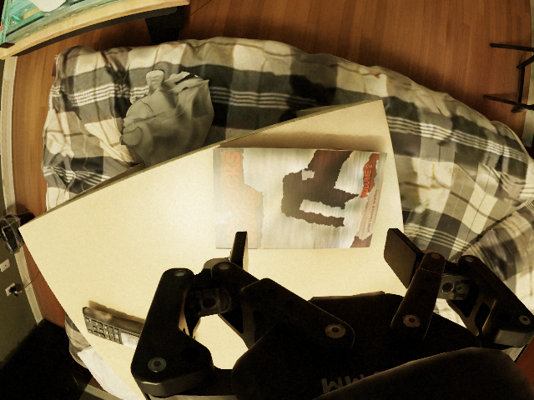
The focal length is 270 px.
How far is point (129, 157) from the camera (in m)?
0.708
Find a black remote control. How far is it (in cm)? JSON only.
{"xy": [118, 326], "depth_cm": 32.9}
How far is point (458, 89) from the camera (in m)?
1.191
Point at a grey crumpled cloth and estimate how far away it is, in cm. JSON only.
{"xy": [156, 137], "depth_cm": 55.0}
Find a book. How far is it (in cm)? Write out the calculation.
Pixel: (249, 183)
Endpoints: (213, 197), (380, 197)
Span in the image = 380 - 213 = 167 px
Actual span ~ 16.9 cm
Distance from the camera = focal length * actual span / span in the image = 270 * 16.9 / 167 = 27.3 cm
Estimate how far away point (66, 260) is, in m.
0.322
